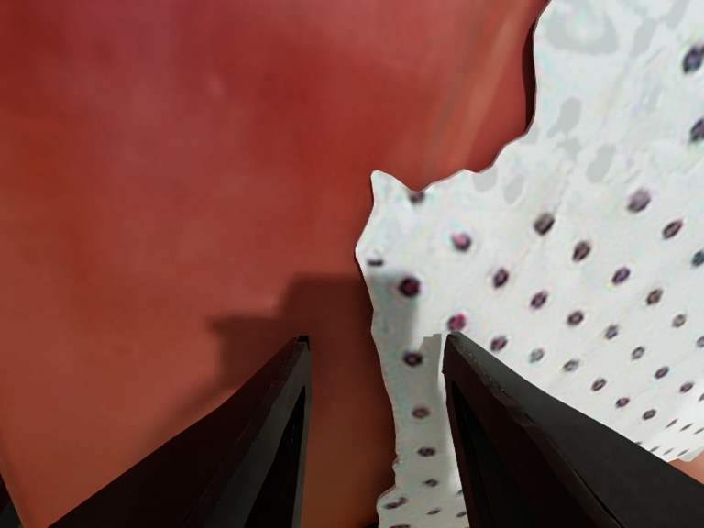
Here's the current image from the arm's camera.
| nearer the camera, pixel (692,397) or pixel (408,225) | pixel (408,225) |
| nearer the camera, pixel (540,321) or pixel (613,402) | pixel (540,321) |
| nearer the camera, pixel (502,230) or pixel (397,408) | pixel (502,230) |
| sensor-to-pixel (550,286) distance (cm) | 11.2 |
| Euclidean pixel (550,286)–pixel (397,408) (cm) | 7.1 |
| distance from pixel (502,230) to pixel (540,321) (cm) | 4.2 |
